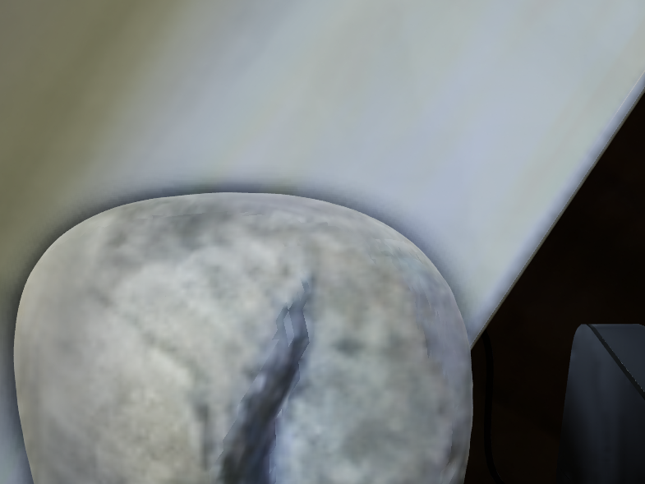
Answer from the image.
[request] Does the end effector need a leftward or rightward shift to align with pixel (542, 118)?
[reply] Right
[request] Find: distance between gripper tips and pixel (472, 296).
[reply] 3.1 cm
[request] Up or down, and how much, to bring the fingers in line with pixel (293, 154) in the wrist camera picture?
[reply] 2.0 cm up
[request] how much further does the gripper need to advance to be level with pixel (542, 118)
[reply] 1.6 cm
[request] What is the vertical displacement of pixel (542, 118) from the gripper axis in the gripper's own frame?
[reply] 2.4 cm up
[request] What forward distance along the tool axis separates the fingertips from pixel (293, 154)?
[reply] 1.5 cm
